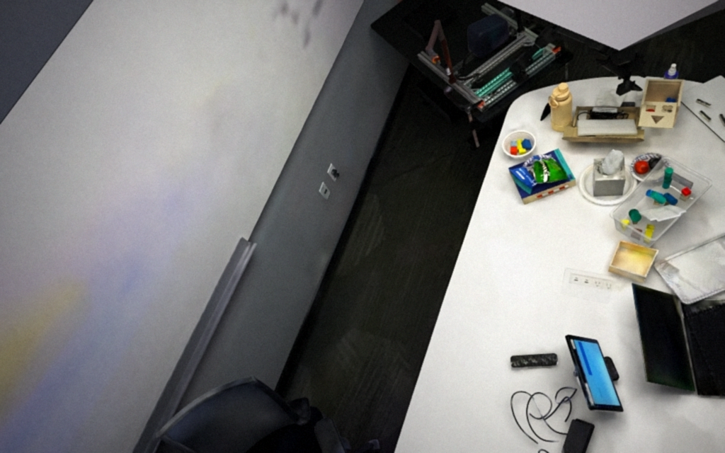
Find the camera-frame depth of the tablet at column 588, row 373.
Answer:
Its depth is about 163 cm.
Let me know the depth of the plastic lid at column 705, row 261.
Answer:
Its depth is about 180 cm.
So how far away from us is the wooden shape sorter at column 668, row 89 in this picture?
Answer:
About 209 cm.
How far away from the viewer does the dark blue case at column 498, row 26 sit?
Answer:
Around 252 cm.
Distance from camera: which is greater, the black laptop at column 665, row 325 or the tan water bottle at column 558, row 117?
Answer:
Probably the tan water bottle.
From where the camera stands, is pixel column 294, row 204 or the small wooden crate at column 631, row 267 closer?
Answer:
It looks like the small wooden crate at column 631, row 267 is nearer.
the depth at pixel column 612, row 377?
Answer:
Roughly 171 cm from the viewpoint.
